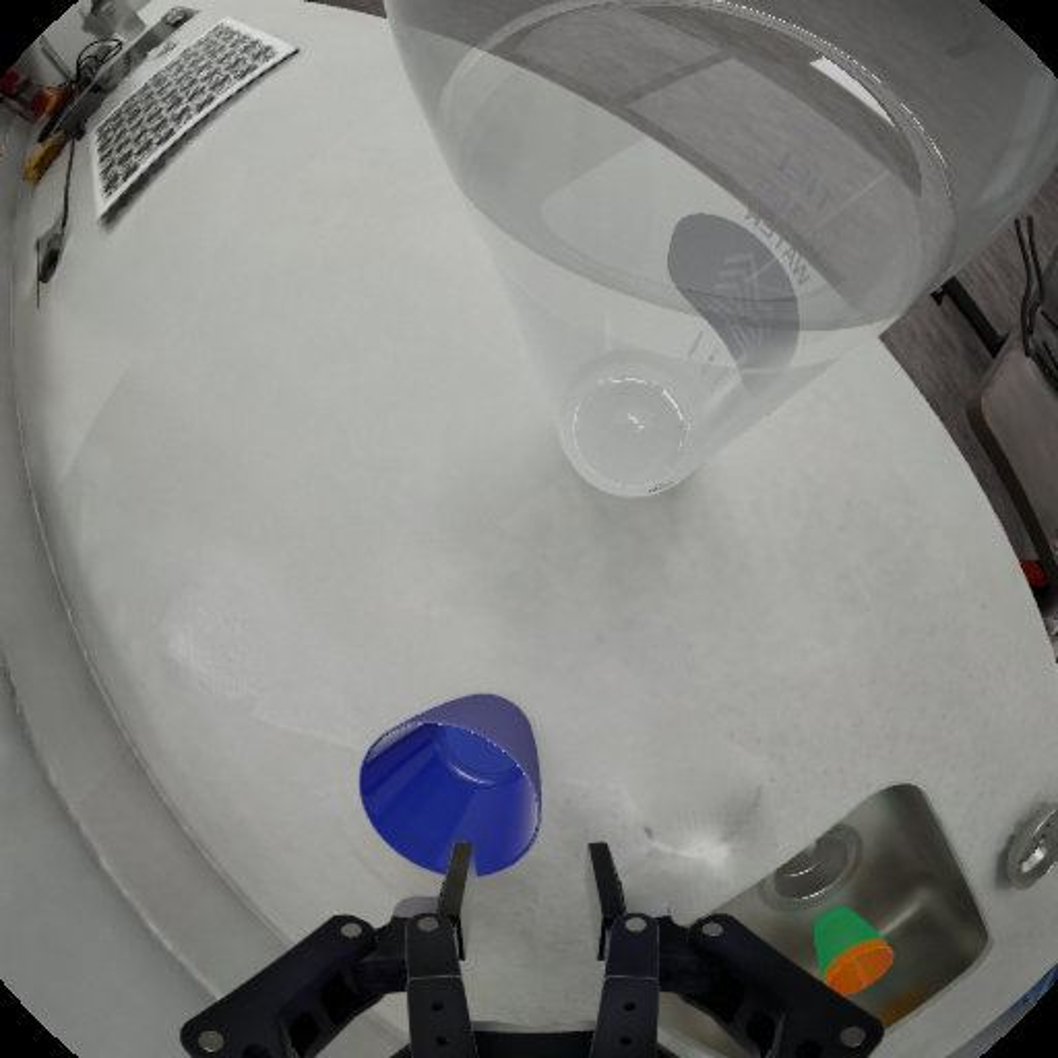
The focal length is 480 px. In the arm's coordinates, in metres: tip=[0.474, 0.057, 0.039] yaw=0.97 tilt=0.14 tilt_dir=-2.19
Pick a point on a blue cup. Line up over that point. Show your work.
Blue cup: pixel (472, 782)
Spot straight below the gripper: (559, 740)
Gap right in the image ≈ -0.046 m
Gap up in the image ≈ -0.024 m
Image right, in the arm's axes = (cos(yaw), sin(yaw)) = (cos(0.97), sin(0.97)) = (0.565, 0.825)
Image up, in the arm's axes = (-sin(yaw), cos(yaw)) = (-0.825, 0.565)
Move = gap right × image right + gap up × image up = -0.046 × (0.565, 0.825) + (-0.024) × (-0.825, 0.565) = (-0.006, -0.052) m
New position = tip + move = (0.474, 0.057) + (-0.006, -0.052) = (0.468, 0.005) m
Distance to move = √((-0.006)² + (-0.052)²) = 0.052 m
Lined up before the move (within 0.02 m)? 0.052 ≥ 0.02, so no
